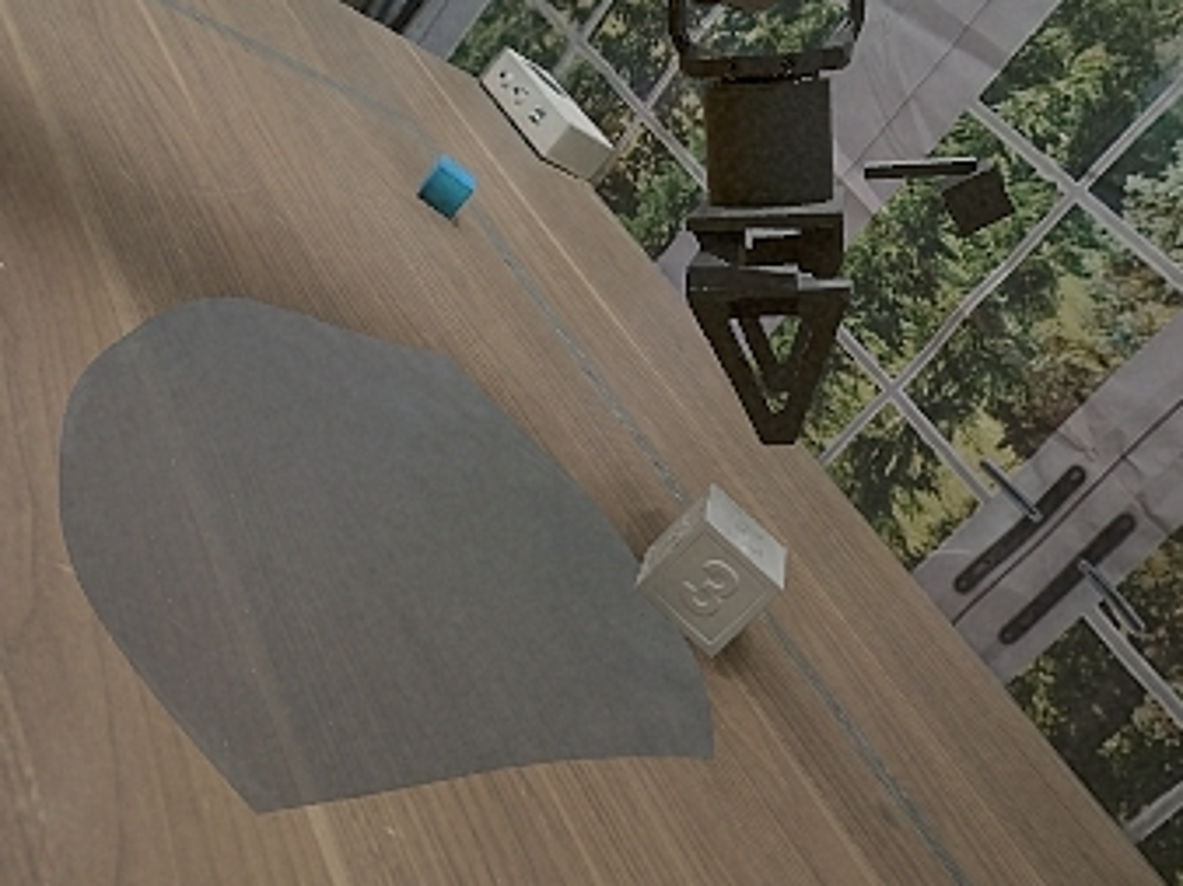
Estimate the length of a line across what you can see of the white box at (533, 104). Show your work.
Actual span: about 15.7 cm
Edge pixels: (493, 58), (594, 174)
Apparent span = sqrt((594 - 493)^2 + (174 - 58)^2) = 154 px
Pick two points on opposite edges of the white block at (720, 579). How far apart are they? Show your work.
Actual span: about 6.3 cm
Edge pixels: (668, 527), (757, 615)
Apparent span = sqrt((757 - 668)^2 + (615 - 527)^2) = 125 px
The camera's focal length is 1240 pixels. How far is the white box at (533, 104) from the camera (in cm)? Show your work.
Distance from the camera = focal length * actual span / apparent span = 1240 * 15.7 / 154 = 126.4 cm
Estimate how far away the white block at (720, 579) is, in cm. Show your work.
Distance from the camera = focal length * actual span / apparent span = 1240 * 6.3 / 125 = 62.5 cm
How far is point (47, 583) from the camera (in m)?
0.35
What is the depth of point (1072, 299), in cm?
88.8
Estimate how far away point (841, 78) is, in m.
1.06
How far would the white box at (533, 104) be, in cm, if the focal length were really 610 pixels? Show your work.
Distance from the camera = focal length * actual span / apparent span = 610 * 15.7 / 154 = 62.2 cm
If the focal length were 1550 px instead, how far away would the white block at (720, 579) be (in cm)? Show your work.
Distance from the camera = focal length * actual span / apparent span = 1550 * 6.3 / 125 = 78.1 cm
